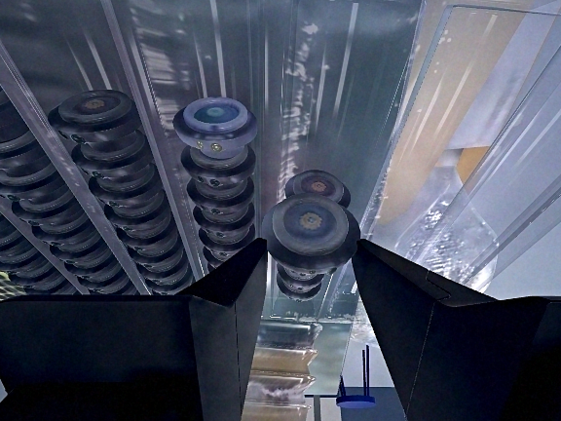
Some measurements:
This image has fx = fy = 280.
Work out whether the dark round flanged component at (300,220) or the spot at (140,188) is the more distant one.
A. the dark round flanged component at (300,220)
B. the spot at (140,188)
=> B
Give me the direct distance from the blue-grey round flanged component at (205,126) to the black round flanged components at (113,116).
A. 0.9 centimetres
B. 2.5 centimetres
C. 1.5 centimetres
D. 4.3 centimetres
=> D
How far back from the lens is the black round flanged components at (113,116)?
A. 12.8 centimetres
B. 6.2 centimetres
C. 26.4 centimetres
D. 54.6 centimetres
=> A
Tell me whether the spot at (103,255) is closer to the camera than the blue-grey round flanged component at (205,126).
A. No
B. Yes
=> A
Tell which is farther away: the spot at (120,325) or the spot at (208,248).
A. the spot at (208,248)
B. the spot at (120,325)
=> A
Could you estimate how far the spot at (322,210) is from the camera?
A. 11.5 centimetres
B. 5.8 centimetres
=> A
